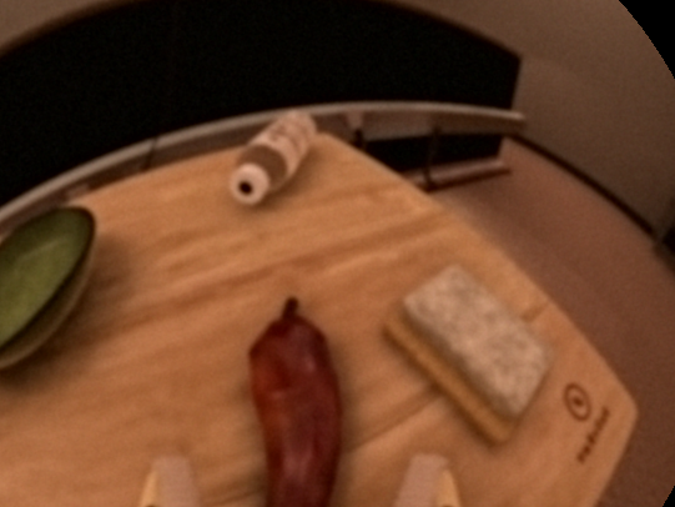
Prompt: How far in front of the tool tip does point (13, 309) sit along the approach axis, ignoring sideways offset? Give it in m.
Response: Around 0.085m to go.

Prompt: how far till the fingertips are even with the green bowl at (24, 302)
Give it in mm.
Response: Approx. 91mm.

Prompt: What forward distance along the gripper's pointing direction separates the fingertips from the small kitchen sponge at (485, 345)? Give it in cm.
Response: I'd say 4.3cm.

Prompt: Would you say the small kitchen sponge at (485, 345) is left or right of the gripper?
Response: Right!

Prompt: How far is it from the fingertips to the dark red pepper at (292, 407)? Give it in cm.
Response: Approximately 3.8cm.

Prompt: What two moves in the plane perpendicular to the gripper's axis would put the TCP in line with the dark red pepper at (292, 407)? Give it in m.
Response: It's 0.004m left and 0.030m up.

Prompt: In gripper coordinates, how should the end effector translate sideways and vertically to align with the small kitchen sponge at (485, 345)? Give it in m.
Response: It's 0.112m right and 0.053m up.

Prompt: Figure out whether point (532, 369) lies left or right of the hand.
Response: Right, no doubt.

